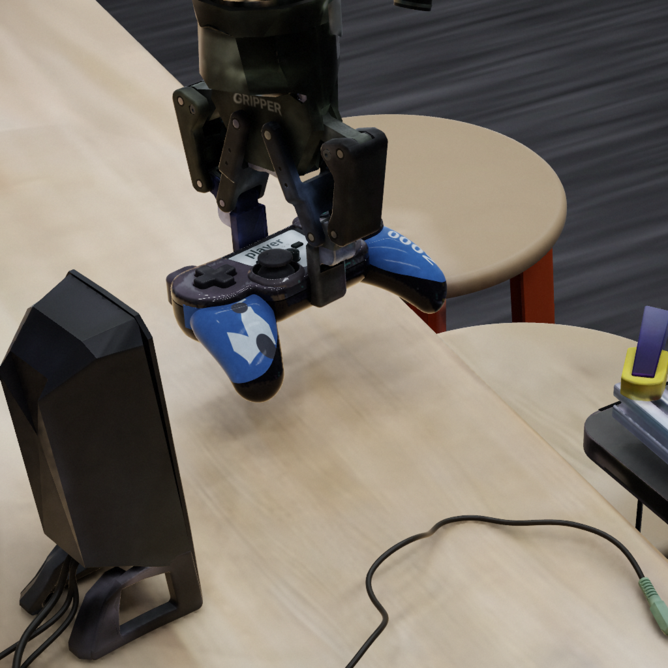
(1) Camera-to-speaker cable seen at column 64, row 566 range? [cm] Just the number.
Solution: 95.8
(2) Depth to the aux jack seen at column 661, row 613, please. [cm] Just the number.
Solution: 96.5
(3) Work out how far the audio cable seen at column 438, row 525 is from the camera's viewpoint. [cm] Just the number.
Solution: 102.3
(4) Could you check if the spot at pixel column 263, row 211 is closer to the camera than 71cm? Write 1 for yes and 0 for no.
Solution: 0
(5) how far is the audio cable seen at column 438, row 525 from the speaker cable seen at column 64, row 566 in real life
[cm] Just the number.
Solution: 18.9
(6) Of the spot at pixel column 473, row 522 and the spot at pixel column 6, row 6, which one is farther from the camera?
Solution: spot at pixel column 6, row 6
